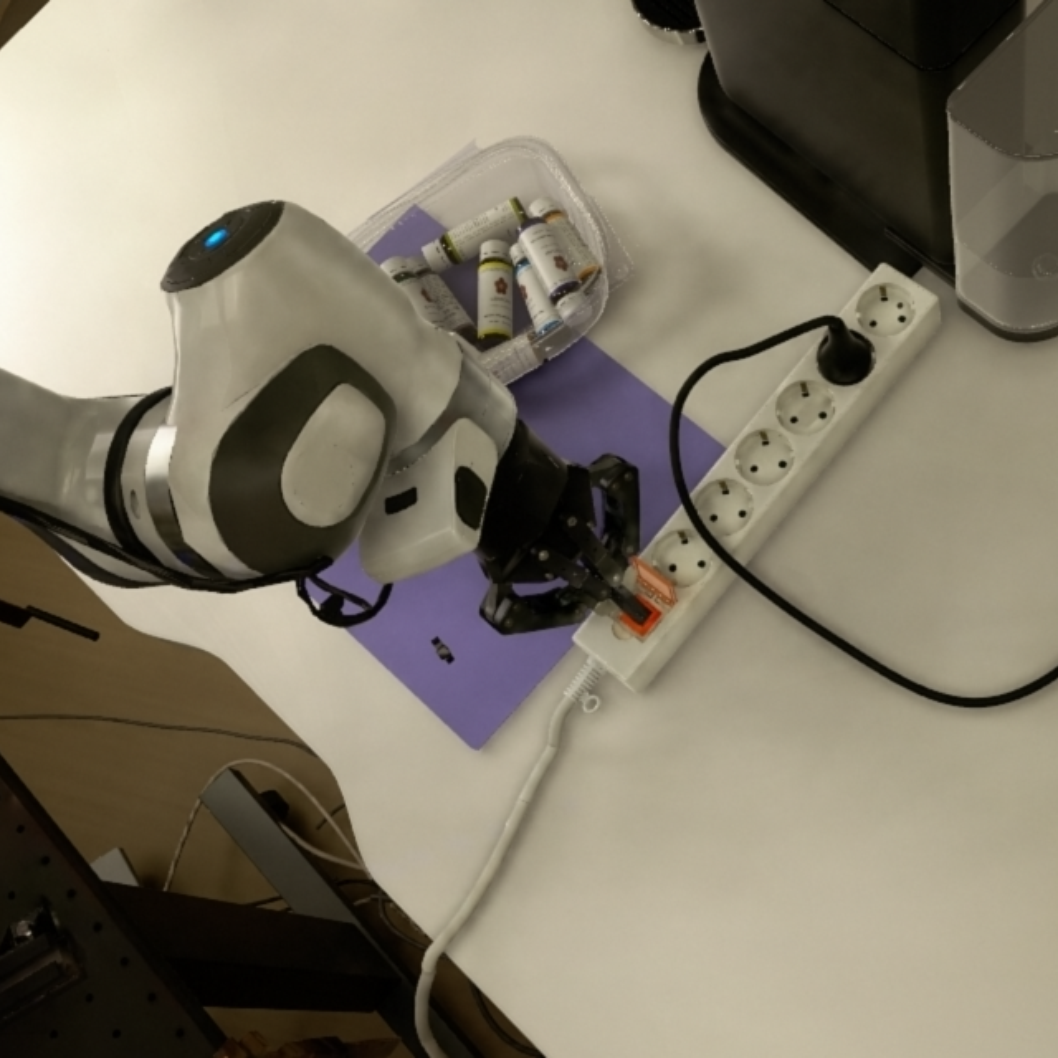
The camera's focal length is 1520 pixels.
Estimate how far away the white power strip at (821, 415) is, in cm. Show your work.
Actual span ≈ 5.8 cm
Opposite edges: (781, 383), (848, 437)
Span in the image = √((848 − 781)² + (437 − 383)²) = 86 px
Distance from the camera = focal length × actual span ÷ span in the image = 1520 × 5.8 ÷ 86 = 102.5 cm
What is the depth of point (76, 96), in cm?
122.3
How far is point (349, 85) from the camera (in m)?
1.177
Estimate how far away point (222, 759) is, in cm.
182.1
